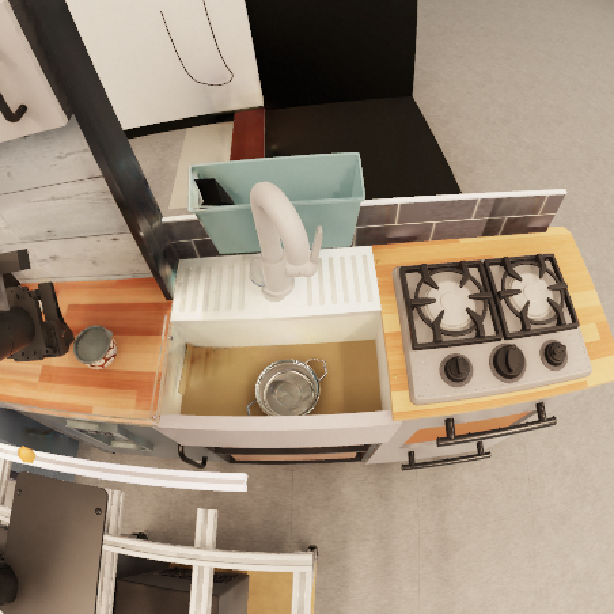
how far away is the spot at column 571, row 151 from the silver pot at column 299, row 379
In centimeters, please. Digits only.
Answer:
162.7
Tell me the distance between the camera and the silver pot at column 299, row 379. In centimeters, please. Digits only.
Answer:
66.2
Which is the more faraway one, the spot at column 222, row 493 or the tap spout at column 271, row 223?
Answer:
spot at column 222, row 493
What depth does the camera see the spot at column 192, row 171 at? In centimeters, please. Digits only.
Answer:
49.9
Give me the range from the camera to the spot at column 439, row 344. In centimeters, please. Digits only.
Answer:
54.5
